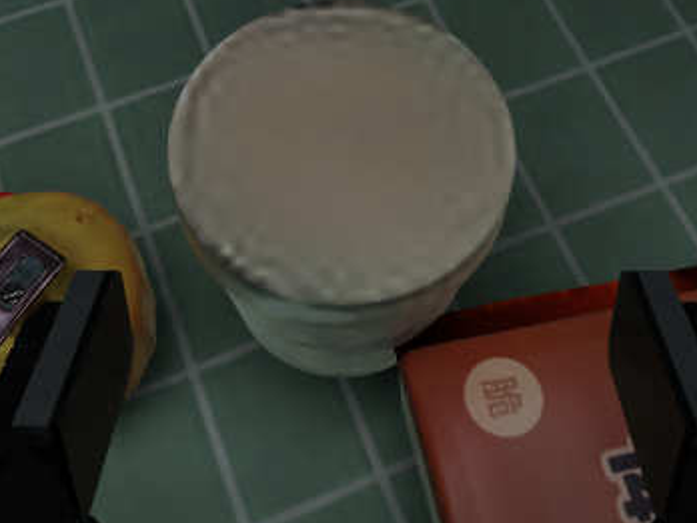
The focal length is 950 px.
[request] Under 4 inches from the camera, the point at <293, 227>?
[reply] no
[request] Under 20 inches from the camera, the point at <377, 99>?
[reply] yes
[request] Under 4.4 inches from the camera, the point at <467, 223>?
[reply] no
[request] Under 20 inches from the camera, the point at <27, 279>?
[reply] yes
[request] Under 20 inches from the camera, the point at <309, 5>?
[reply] yes
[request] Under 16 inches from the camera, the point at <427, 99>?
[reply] yes
